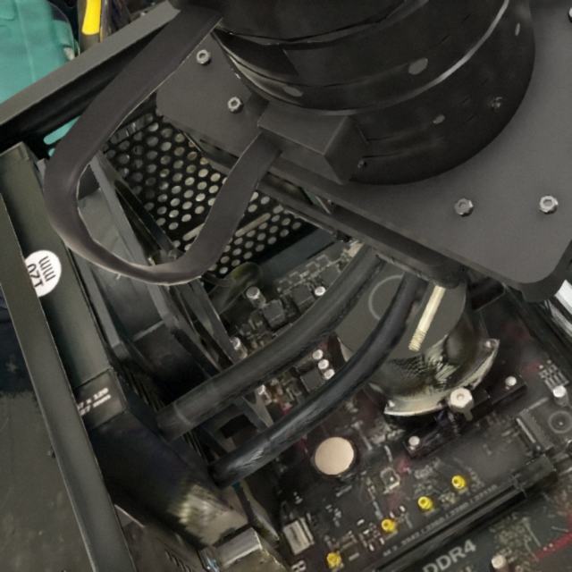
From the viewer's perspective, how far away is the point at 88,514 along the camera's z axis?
1.002 feet

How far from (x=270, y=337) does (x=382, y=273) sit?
0.313ft

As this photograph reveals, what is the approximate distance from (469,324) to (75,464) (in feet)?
0.679

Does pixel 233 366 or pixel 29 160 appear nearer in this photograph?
pixel 233 366

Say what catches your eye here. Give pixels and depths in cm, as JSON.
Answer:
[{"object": "long silver screw", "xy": [431, 305], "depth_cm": 29.1}]

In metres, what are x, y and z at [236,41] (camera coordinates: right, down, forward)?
(-0.009, -0.042, 0.168)

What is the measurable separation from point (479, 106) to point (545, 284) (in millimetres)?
36

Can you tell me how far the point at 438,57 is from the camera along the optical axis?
0.161m

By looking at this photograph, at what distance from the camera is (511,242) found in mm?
187

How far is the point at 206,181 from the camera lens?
1.706 feet

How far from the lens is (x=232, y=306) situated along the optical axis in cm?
57.6

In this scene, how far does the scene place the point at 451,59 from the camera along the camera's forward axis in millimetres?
163

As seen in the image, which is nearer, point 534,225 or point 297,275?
point 534,225

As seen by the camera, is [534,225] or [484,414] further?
[484,414]

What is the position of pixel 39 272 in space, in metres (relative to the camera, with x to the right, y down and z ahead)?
(-0.097, -0.005, 0.381)

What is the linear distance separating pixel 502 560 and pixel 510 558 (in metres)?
0.011

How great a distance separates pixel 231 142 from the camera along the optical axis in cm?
21.6

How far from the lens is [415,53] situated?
0.157 metres
